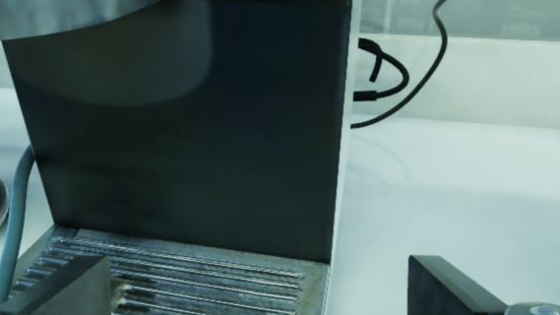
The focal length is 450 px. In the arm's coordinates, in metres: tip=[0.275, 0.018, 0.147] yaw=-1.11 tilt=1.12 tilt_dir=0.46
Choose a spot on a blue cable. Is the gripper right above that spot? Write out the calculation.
Blue cable: pixel (12, 241)
Where the gripper would land: below the picture
Error right in the picture ~ -0.147 m
Error up in the picture ~ 0.114 m
Picture right, in the arm's axes = (cos(yaw), sin(yaw)) = (cos(-1.11), sin(-1.11)) = (0.445, -0.896)
Picture up, in the arm's axes = (-sin(yaw), cos(yaw)) = (0.896, 0.445)
Move = error right * picture right + error up * picture up = -0.147 * (0.445, -0.896) + 0.114 * (0.896, 0.445) = (0.037, 0.182) m
Target = tip + move = (0.275, 0.018) + (0.037, 0.182) = (0.312, 0.200) m
Length of the move = sqrt(0.037**2 + 0.182**2) = 0.186 m
Lined up (within 0.02 m)? 0.186 >= 0.02, so no
